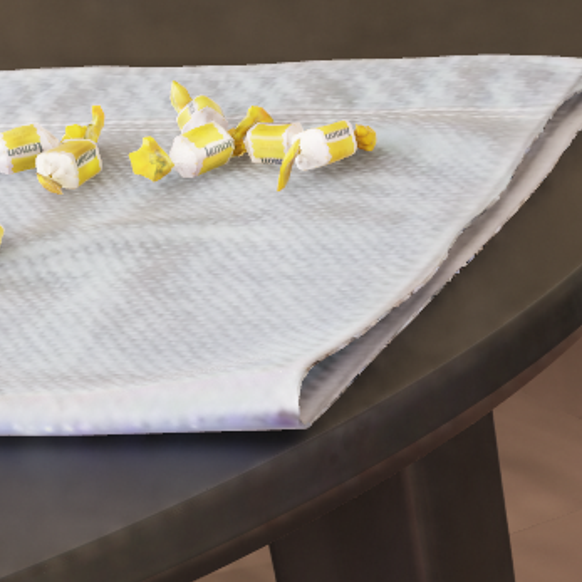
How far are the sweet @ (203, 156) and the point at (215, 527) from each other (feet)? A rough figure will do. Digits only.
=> 1
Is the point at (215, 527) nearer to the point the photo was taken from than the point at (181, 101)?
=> yes
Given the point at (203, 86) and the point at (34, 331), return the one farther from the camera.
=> point at (203, 86)
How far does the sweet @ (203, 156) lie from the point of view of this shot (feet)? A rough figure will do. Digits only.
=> 5
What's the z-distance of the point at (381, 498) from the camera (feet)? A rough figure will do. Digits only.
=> 4
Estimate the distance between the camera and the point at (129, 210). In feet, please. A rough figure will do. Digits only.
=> 5
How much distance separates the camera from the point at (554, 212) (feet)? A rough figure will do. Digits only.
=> 5
